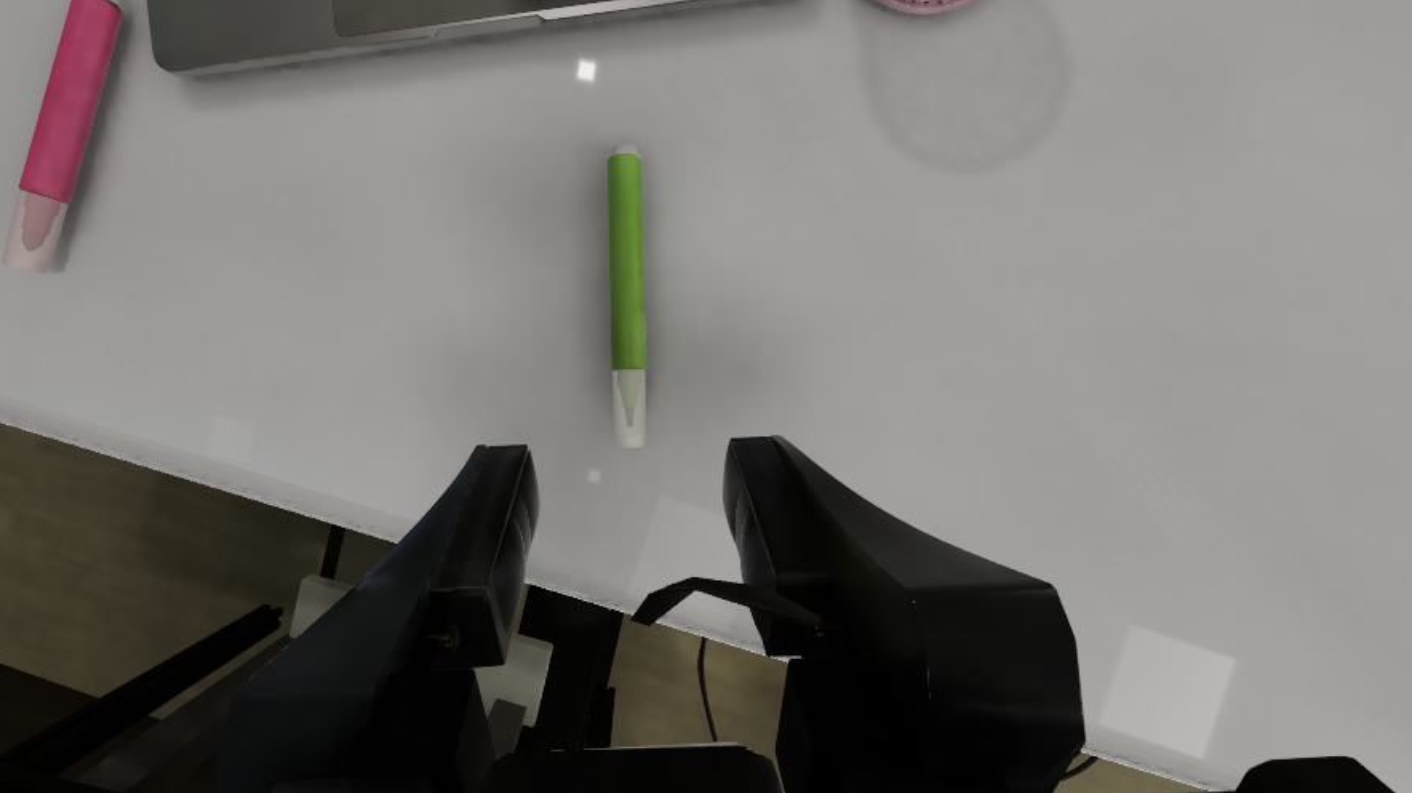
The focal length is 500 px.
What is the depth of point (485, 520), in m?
0.096
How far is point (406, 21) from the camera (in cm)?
21.5
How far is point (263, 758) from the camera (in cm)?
6.0
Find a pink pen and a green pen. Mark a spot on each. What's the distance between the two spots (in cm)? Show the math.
Pink pen: at (55, 181), depth ≈ 21.7 cm
Green pen: at (635, 349), depth ≈ 20.8 cm
Gap in the image plane ≈ 26.3 cm
Depth gap = 21.7 − 20.8 = 0.9 cm
Total distance = √(gap in the image plane² + depth gap²) = √(26.3² + 0.9²) = 26.3 cm
